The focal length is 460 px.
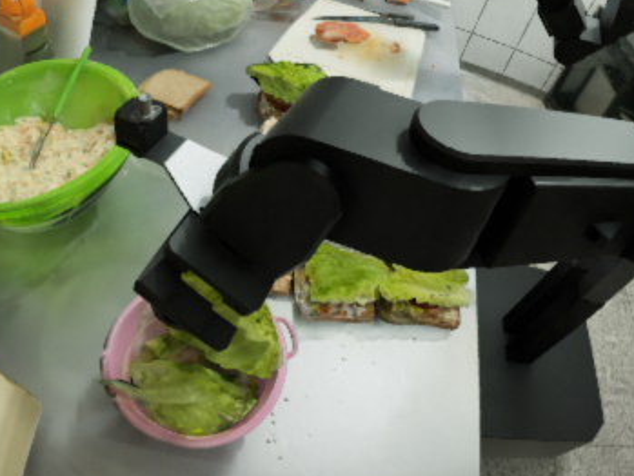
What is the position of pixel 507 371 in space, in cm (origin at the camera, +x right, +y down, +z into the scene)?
(52.1, 37.6, 116.4)

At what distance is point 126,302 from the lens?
0.475 m

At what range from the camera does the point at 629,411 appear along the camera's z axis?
4.602 feet

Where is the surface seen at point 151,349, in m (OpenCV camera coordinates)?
(-0.156, 0.102, 0.405)

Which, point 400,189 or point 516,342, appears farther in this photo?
point 516,342

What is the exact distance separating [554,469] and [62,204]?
5.026ft

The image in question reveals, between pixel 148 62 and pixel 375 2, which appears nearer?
pixel 148 62

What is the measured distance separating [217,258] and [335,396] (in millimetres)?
258

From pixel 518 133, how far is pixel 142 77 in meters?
0.689

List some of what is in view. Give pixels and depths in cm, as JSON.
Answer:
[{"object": "pale green lettuce", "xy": [168, 391], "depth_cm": 36.5}, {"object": "grater", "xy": [15, 28], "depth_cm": 48.3}]

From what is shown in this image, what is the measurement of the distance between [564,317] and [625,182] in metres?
0.920

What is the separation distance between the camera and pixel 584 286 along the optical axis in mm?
911

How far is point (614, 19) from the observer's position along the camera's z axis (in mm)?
705

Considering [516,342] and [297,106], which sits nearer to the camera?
[297,106]

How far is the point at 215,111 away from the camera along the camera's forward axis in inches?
27.10

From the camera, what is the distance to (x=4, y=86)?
503 millimetres

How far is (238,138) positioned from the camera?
0.661 m

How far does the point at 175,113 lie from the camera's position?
2.144 ft
